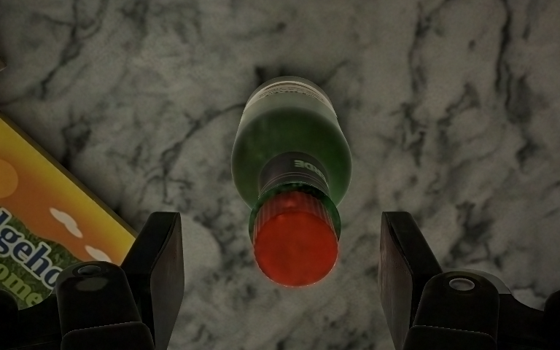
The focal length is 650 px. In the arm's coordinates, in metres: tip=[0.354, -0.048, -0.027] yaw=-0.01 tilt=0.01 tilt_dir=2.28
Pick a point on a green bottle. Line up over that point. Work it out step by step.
Green bottle: pixel (292, 133)
Spot straight below the gripper: (280, 224)
Gap right in the image ≈ 0.004 m
Gap up in the image ≈ 0.009 m
Image right, in the arm's axes = (cos(yaw), sin(yaw)) = (cos(-0.01), sin(-0.01)) = (1.000, -0.010)
Image up, in the arm's axes = (-sin(yaw), cos(yaw)) = (0.010, 1.000)
Move = gap right × image right + gap up × image up = 0.004 × (1.000, -0.010) + 0.009 × (0.010, 1.000) = (0.004, 0.009) m
Goal = tip + move = (0.354, -0.048) + (0.004, 0.009) = (0.358, -0.039) m
Distance to move = √(0.004² + 0.009²) = 0.010 m
Already lined up (within 0.02 m)? 0.010 < 0.02, so yes
